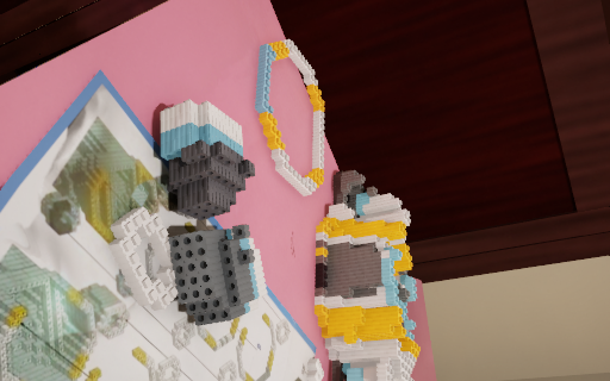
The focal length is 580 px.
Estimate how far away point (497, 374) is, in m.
1.631
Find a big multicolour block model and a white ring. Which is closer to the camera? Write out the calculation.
Big multicolour block model: pixel (353, 250), depth ≈ 39.5 cm
White ring: pixel (128, 235), depth ≈ 22.9 cm
Depths: 22.9 < 39.5
Closer: white ring
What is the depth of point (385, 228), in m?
0.401
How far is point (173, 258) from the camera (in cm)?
24.7
